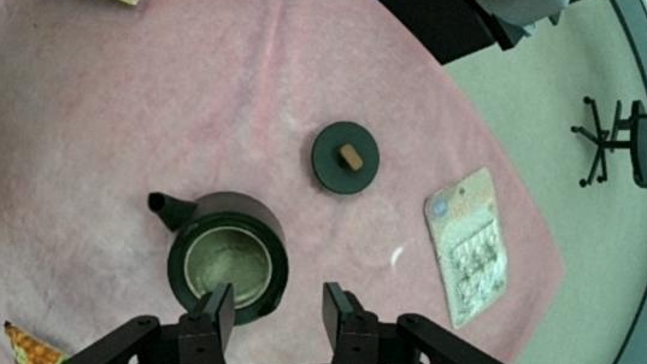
**How far in front of the end effector tip, along its axis, is the dark lid at pixel (x=345, y=160)? Write numbers in words.**
ten centimetres

**In this wrist-cam shot, is the black teapot at pixel (x=204, y=244) on the left or the right side of the fingers?**
left

**In the wrist cam, what up/down offset separates the end effector's pointing axis from pixel (x=521, y=28)? Write numbers in words.**
twenty-six centimetres up

**gap between jaw tips and pixel (x=445, y=56)? Write numbers in words.**
forty-two centimetres

**Along the tool's up/down axis, how far is the dark lid at pixel (x=345, y=160) from the gripper's pointing line? Write numbers in words.**
seven centimetres up

